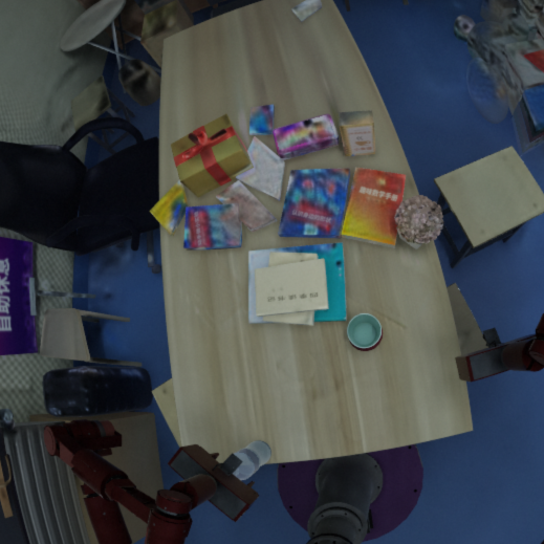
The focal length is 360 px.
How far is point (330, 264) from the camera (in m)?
0.921
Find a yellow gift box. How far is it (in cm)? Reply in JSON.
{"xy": [196, 153], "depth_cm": 98.5}
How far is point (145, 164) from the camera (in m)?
1.534
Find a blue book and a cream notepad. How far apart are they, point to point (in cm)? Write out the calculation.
Blue book: at (309, 201), depth ≈ 96.7 cm
Cream notepad: at (295, 288), depth ≈ 89.4 cm
Offset across the image ≈ 24.4 cm
Depth offset = 96.7 - 89.4 = 7.3 cm
Distance = √(offset across the image² + depth offset²) = √(24.4² + 7.3²) = 25.5 cm
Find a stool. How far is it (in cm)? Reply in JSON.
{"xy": [486, 183], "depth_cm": 112.0}
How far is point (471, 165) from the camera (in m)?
1.150
